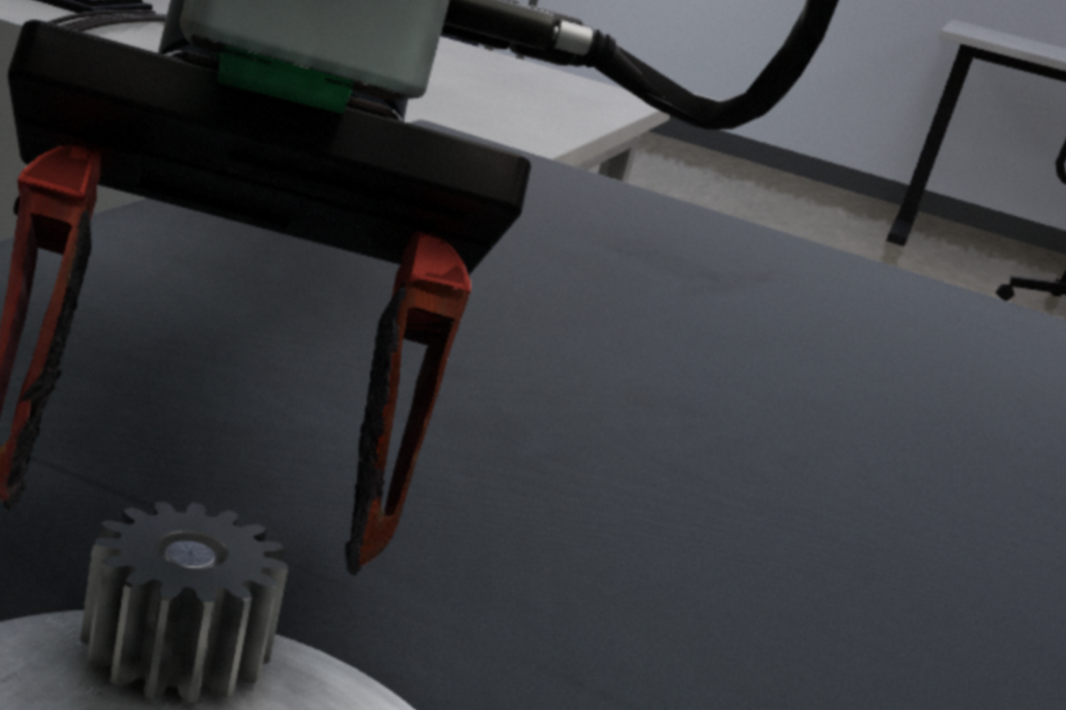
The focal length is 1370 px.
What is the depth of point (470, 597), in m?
0.373
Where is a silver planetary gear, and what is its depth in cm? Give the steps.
Position in the image: (159, 597)
Opposite edges: (86, 588), (278, 614)
Span in the image = √((278 - 86)² + (614 - 588)²) = 194 px
True span ≈ 4.2 cm
Depth = focal length × true span / span in the image = 1370 × 4.2 / 194 = 29.7 cm
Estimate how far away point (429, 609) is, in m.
0.364
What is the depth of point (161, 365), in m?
0.468
